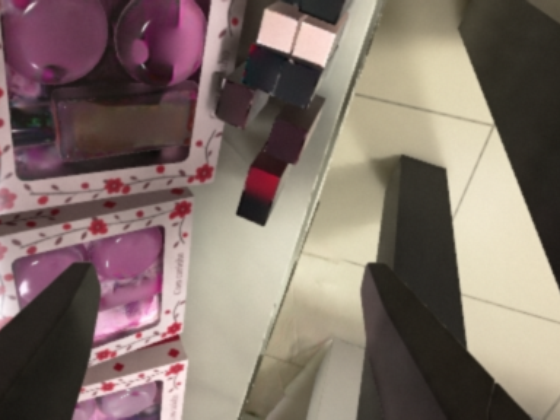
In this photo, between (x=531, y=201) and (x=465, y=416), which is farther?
(x=531, y=201)

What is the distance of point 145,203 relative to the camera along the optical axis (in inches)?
14.44

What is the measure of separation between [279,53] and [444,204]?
3.558ft

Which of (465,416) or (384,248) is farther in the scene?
(384,248)

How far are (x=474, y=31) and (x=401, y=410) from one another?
111.1cm

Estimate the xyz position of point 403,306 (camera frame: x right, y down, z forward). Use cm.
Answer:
(2.3, 1.8, 8.9)

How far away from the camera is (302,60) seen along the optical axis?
0.277 metres

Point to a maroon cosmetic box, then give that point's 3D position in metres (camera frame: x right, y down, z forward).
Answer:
(295,139), at (0.010, -0.045, 0.300)

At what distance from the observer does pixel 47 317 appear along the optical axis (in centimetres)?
8.3

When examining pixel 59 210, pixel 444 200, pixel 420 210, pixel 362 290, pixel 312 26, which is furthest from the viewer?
pixel 444 200

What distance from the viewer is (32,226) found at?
31.9 cm

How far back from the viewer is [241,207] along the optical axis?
0.340m

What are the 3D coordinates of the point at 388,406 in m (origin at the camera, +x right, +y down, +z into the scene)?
(0.021, 0.038, 0.092)

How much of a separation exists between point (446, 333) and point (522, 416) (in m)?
0.017

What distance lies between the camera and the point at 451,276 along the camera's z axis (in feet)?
3.312

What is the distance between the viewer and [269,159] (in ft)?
1.103

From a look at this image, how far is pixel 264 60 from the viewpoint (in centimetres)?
27.8
